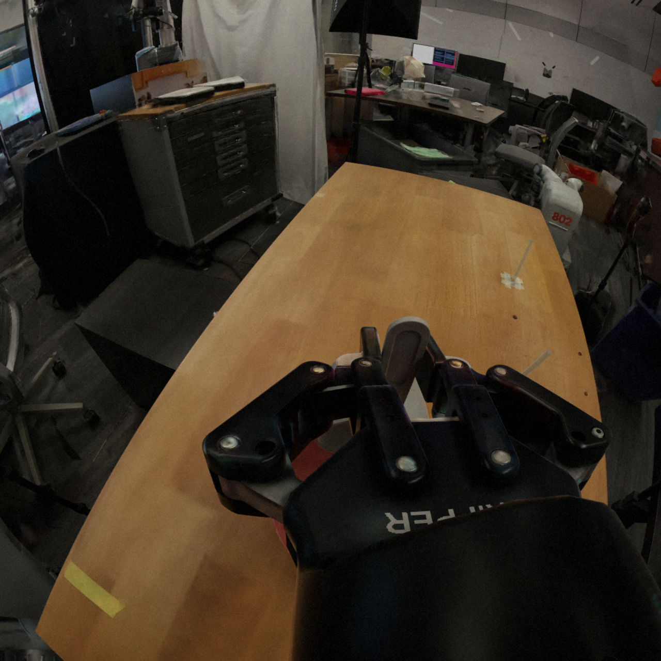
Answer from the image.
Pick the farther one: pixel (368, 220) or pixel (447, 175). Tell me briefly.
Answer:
Looking at pixel (368, 220) and pixel (447, 175), the one further back is pixel (447, 175).
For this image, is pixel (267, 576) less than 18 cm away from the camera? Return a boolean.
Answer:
false
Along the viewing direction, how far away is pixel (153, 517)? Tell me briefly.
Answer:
From the lens, pixel (153, 517) is about 27.8 cm away.
